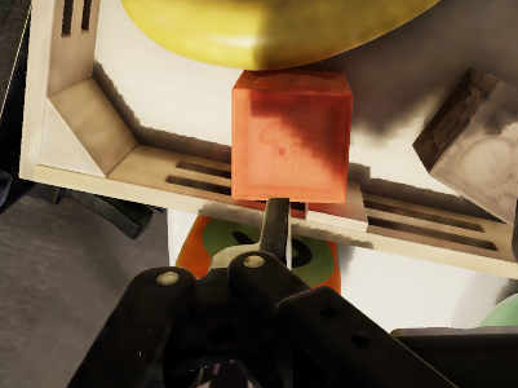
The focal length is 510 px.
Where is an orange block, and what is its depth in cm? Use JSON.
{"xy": [279, 126], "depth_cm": 22.9}
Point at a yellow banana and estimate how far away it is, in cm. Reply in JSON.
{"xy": [352, 16], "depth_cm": 22.8}
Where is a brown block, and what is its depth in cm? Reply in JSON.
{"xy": [510, 146], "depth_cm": 23.7}
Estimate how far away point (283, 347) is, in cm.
9.8
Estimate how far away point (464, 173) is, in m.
0.240
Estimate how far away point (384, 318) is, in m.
0.327
